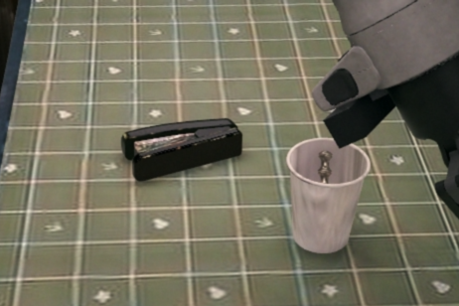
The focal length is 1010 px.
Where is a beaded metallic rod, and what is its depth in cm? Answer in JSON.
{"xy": [324, 164], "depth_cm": 90.7}
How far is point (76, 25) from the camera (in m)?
1.27
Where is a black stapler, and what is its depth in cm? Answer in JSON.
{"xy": [189, 140], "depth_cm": 100.8}
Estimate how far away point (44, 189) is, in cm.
99.1
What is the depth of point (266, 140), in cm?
106.2
